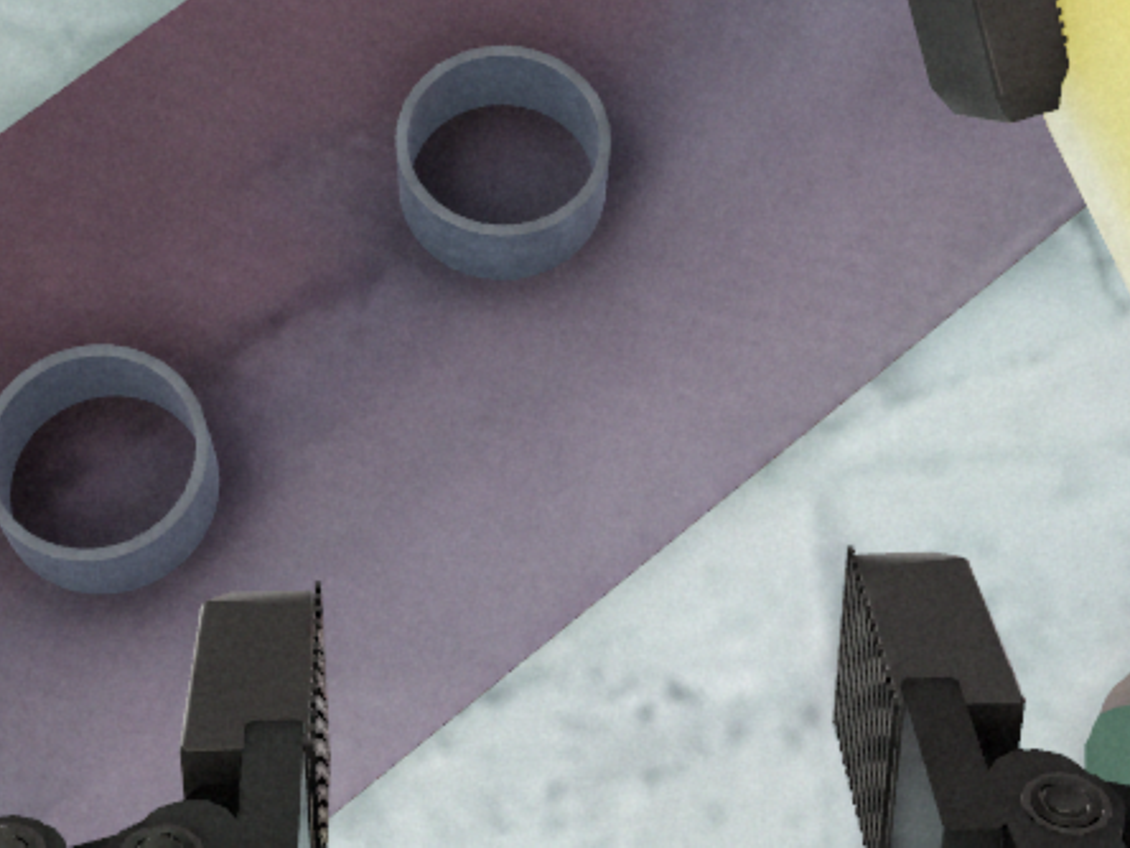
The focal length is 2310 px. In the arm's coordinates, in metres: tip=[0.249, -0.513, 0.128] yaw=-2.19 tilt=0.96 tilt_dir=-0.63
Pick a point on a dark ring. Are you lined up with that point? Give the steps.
Dark ring: at (16, 401)
Spot straight below the gripper: below the image
Error right in the image ≈ -0.065 m
Error up in the image ≈ 0.067 m
Image right, in the arm's axes = (cos(yaw), sin(yaw)) = (cos(-2.19), sin(-2.19)) = (-0.580, -0.814)
Image up, in the arm's axes = (-sin(yaw), cos(yaw)) = (0.814, -0.580)
Move = error right · image right + error up · image up = -0.065 · (-0.580, -0.814) + 0.067 · (0.814, -0.580) = (0.092, 0.014) m
Goal = tip + move = (0.249, -0.513) + (0.092, 0.014) = (0.341, -0.499) m
Distance to move = √(0.092² + 0.014²) = 0.093 m
Lined up (within 0.02 m)? 0.093 ≥ 0.02, so no
